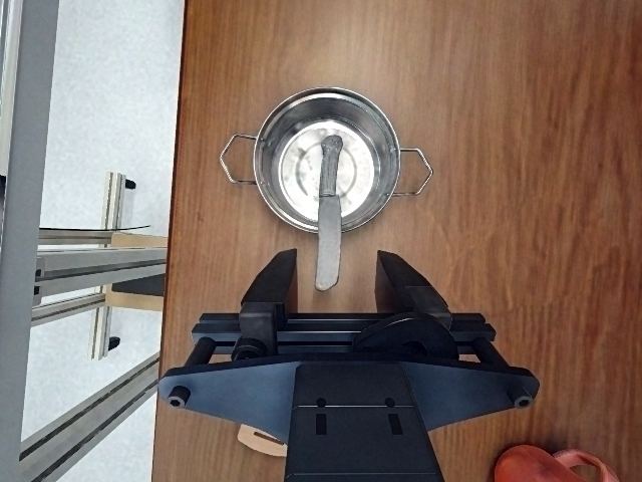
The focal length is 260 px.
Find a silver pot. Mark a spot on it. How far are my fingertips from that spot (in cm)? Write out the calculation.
Where the fingertips would meet: pixel (336, 271), depth ≈ 12.8 cm
Silver pot: pixel (294, 129), depth ≈ 20.4 cm
Ahead = object depth - fingertip depth = 20.4 - 12.8 = 7.6 cm
Right of the fingertips ≈ -2.8 cm
Down from the fingertips ≈ -10.2 cm
Distance = √(ahead² + right² + down²) = √(7.6² + (-2.8)² + (-10.2)²) = 13.0 cm
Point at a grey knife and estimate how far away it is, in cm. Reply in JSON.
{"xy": [331, 232], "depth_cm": 17.2}
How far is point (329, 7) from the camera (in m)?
0.208
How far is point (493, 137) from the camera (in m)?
0.206
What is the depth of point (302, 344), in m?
0.088
